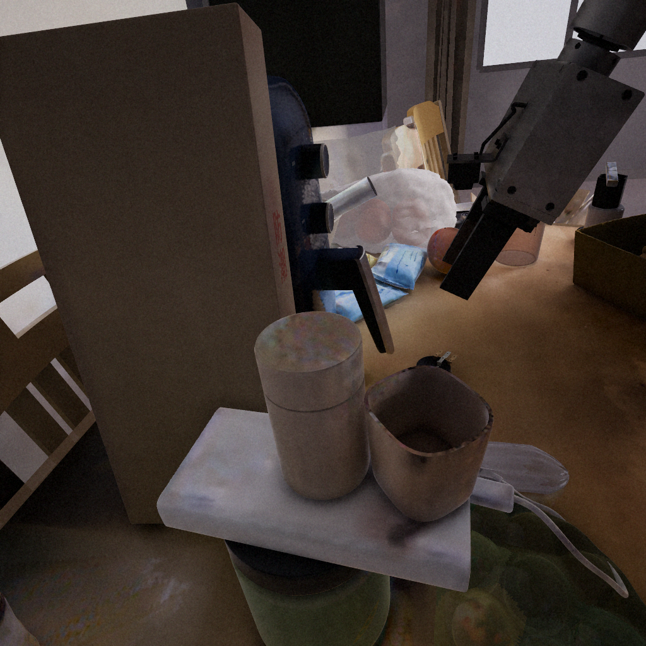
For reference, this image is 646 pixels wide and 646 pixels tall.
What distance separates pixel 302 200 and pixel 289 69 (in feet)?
6.014

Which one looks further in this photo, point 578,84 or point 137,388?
point 137,388

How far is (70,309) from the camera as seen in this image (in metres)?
0.282

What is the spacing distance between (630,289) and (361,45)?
5.633ft

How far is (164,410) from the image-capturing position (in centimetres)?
30.6

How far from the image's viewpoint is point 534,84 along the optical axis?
315 mm

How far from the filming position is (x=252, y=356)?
283 mm

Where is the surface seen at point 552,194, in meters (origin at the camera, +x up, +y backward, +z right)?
(0.081, -0.273, 0.146)

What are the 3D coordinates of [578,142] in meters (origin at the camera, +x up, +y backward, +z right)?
(0.107, -0.255, 0.151)

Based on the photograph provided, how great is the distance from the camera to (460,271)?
1.170 feet

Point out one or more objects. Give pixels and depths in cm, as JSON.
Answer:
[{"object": "small brown container", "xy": [414, 446], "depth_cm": 21.8}, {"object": "cylindrical canister", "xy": [318, 456], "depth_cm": 18.7}]

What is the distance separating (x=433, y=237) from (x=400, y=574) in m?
0.549

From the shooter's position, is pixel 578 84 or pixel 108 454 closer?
pixel 578 84

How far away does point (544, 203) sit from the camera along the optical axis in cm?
27.7

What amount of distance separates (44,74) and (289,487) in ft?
0.830

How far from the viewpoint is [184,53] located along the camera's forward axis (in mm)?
220

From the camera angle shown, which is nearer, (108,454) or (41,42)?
(41,42)

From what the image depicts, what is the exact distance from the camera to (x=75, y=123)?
23.8 centimetres
